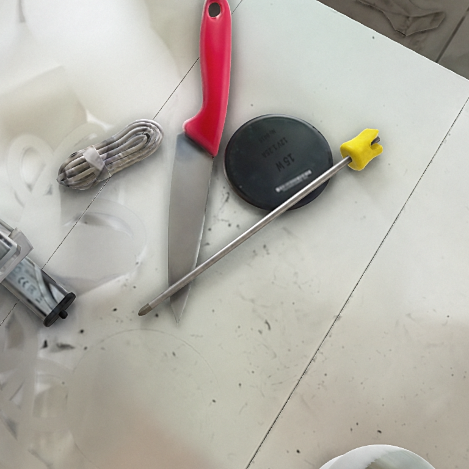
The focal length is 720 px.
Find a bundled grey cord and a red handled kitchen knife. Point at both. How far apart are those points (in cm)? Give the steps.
Bundled grey cord: pixel (111, 155), depth ≈ 56.6 cm
Red handled kitchen knife: pixel (199, 151), depth ≈ 57.9 cm
Gap in the image plane ≈ 7.0 cm
Depth gap = 57.9 − 56.6 = 1.3 cm
Distance = √(gap in the image plane² + depth gap²) = √(7.0² + 1.3²) = 7.1 cm
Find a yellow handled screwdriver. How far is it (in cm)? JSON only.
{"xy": [358, 149], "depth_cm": 55.7}
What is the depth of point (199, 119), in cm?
57.9
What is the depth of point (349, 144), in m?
0.561
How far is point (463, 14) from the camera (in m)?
1.736
